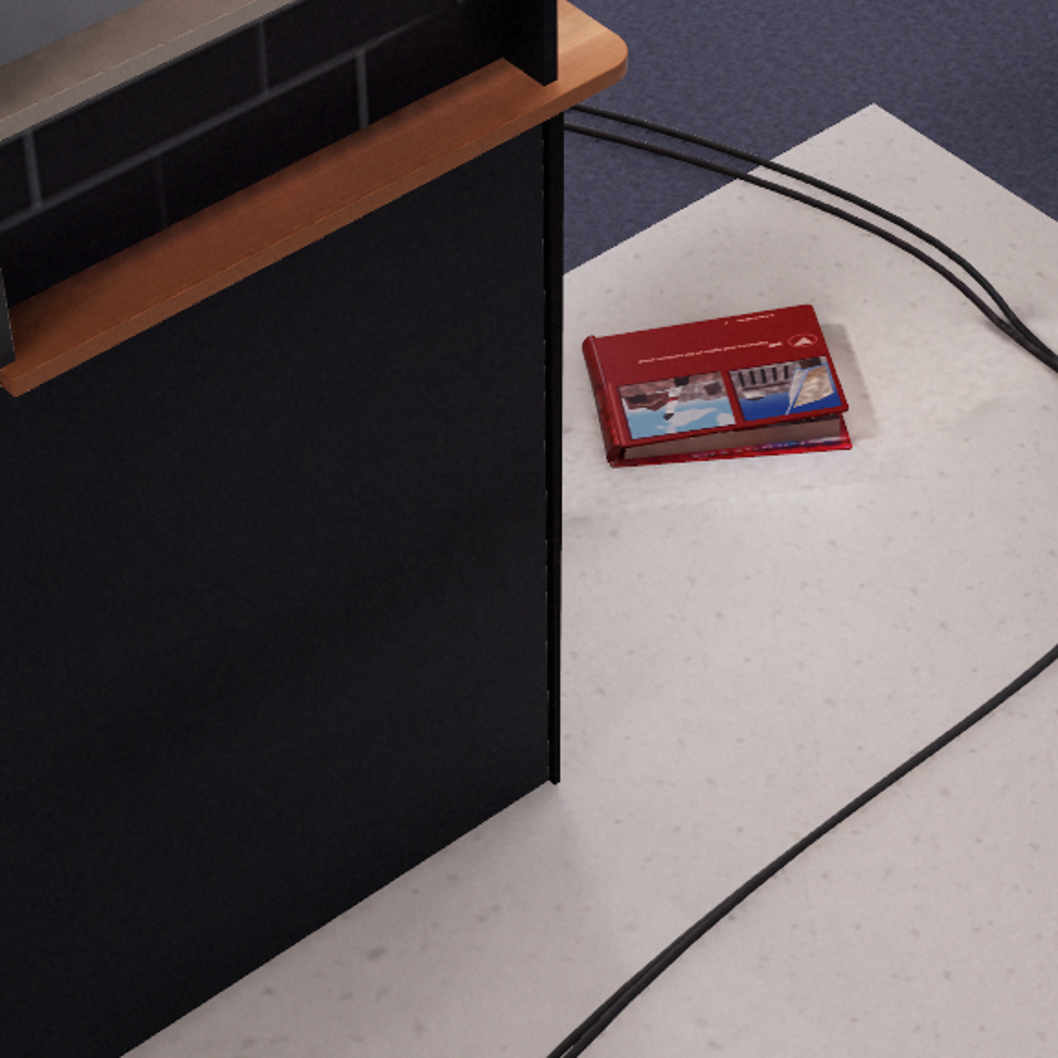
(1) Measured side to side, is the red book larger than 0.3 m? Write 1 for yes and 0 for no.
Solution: 0
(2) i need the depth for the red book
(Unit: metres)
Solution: 2.4 m.
